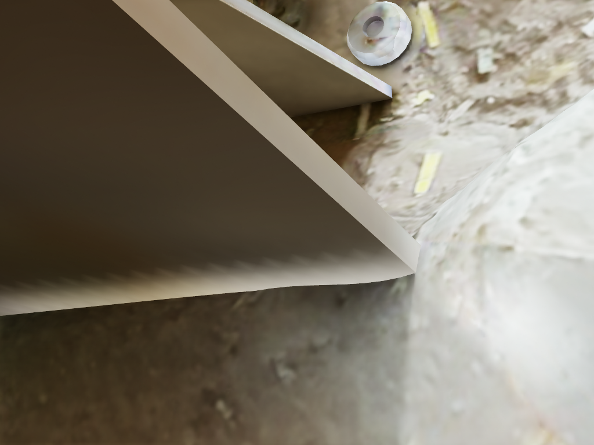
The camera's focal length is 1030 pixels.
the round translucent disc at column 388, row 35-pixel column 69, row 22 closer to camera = Pixel column 69, row 22
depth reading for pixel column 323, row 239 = 34.2 inches
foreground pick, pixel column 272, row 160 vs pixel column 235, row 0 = Pixel column 272, row 160
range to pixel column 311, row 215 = 32.3 inches
